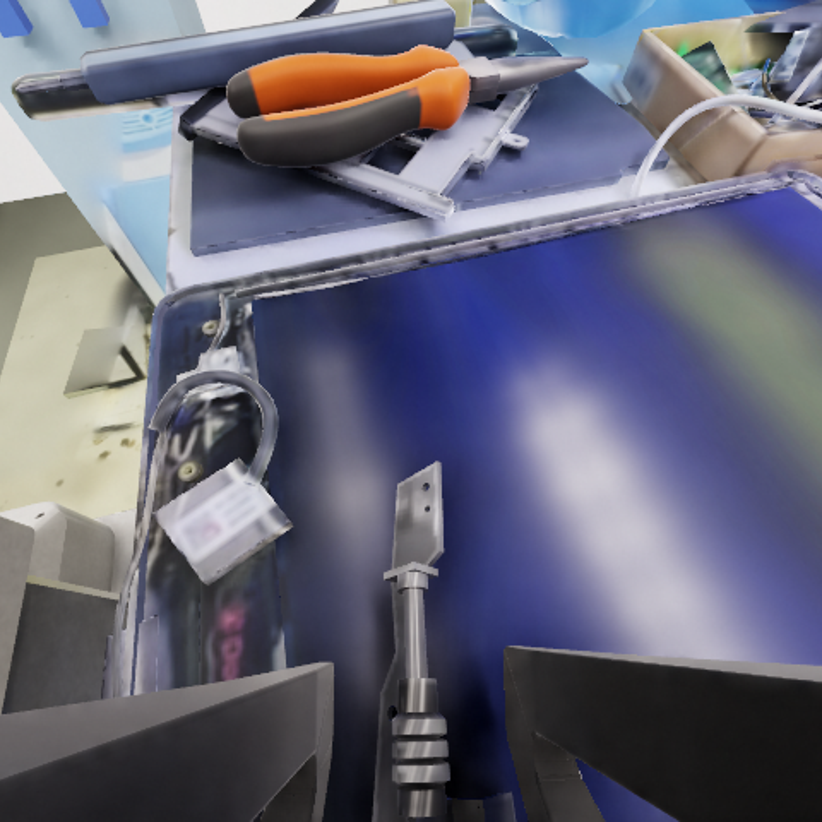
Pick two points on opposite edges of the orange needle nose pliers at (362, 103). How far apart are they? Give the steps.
Actual span ~ 13.5 cm
Edge pixels: (238, 117), (532, 85)
Span in pixels = sqrt((532 - 238)**2 + (117 - 85)**2) = 296 px
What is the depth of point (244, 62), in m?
0.19
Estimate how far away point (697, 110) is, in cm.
16.7
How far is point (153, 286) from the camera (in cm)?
102.6
